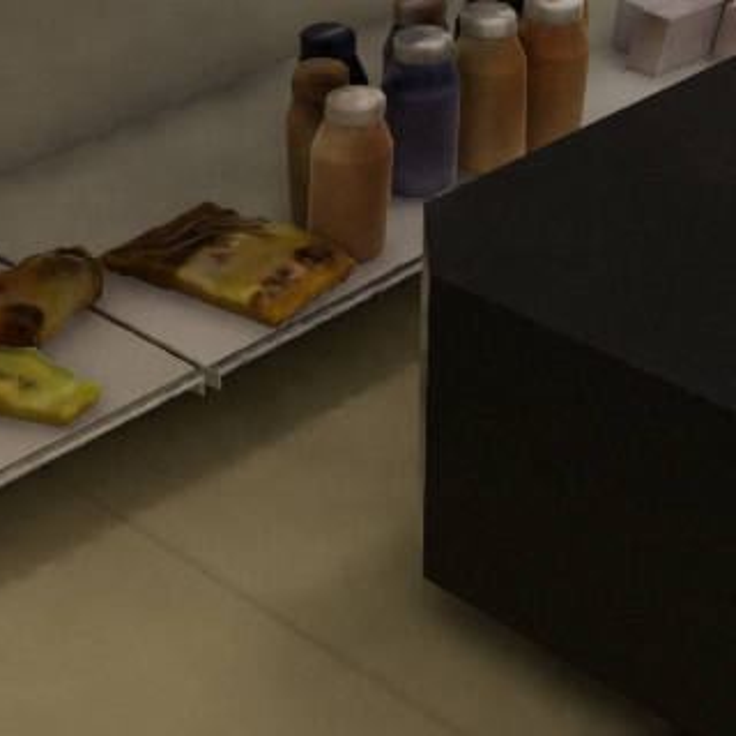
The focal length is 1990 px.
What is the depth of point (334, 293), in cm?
140.5
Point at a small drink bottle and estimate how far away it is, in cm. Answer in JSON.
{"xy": [355, 182], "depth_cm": 139.5}
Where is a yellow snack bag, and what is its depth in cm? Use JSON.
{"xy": [272, 265], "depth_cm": 139.4}
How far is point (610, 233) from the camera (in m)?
1.115
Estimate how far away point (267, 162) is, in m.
1.594
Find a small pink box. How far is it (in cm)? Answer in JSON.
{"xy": [665, 28], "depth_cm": 167.3}
